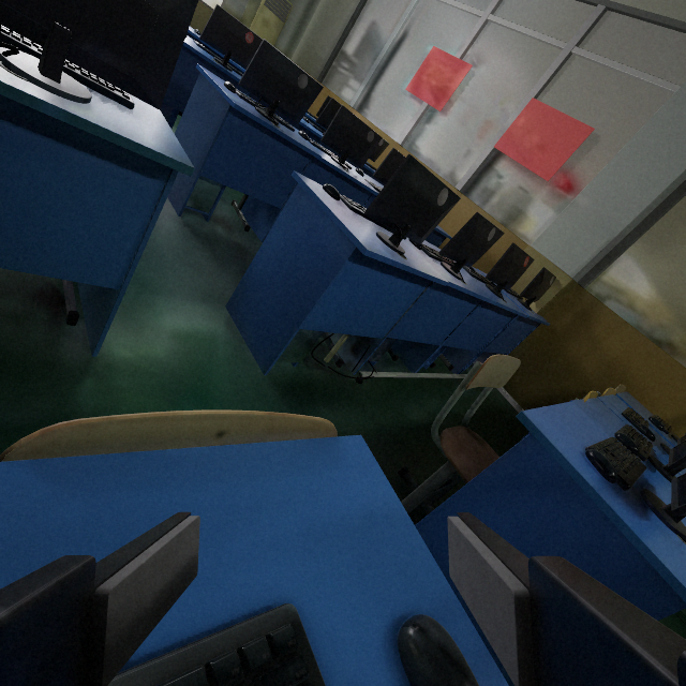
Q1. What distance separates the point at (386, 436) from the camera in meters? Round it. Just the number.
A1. 2.1

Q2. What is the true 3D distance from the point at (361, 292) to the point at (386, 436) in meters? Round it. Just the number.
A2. 0.8

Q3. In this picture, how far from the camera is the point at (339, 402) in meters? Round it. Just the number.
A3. 2.0

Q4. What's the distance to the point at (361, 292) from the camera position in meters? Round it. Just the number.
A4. 1.8

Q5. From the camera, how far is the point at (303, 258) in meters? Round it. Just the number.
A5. 1.7

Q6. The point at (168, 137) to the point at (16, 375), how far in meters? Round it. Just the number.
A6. 0.8

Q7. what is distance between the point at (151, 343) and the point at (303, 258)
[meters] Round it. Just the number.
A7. 0.7

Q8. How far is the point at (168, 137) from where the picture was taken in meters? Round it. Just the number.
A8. 1.1

